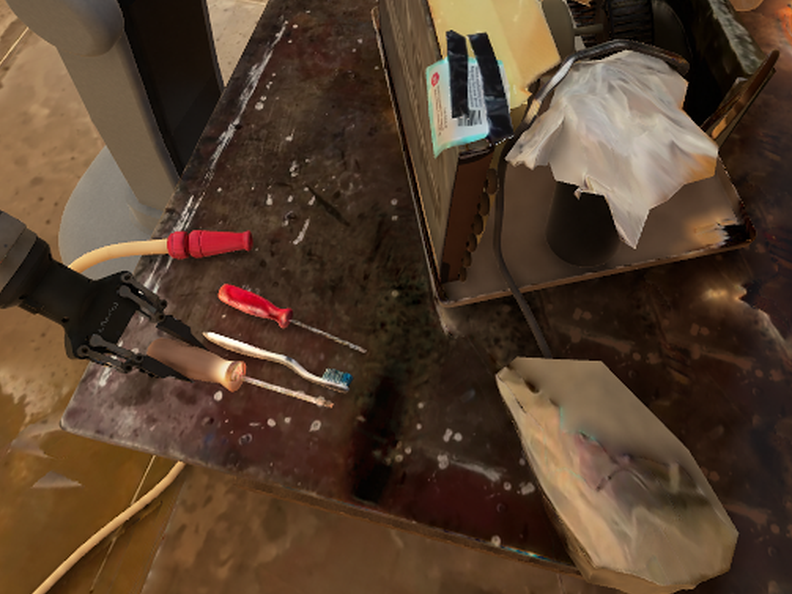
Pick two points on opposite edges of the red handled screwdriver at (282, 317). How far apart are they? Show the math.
Physical size ≈ 18.2 cm
Endpoints: (220, 290), (363, 352)
Apparent size = √((363 - 220)² + (352 - 290)²) = 156 px
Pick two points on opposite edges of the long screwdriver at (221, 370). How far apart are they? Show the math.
Physical size ≈ 20.0 cm
Endpoints: (148, 348), (332, 405)
Apparent size = √((332 - 148)² + (405 - 348)²) = 193 px
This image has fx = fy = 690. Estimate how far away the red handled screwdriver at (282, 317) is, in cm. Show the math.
Depth = focal length · physical size / apparent size = 690 · 18.2 / 156 = 80.5 cm
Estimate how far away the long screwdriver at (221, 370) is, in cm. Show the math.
Depth = focal length · physical size / apparent size = 690 · 20.0 / 193 = 71.5 cm
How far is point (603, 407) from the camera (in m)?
0.665
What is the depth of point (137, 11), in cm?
88.0
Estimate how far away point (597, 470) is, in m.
0.630
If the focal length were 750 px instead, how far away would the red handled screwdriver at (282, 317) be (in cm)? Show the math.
Depth = focal length · physical size / apparent size = 750 · 18.2 / 156 = 87.5 cm
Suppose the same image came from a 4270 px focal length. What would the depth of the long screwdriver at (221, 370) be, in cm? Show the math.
Depth = focal length · physical size / apparent size = 4270 · 20.0 / 193 = 442.5 cm
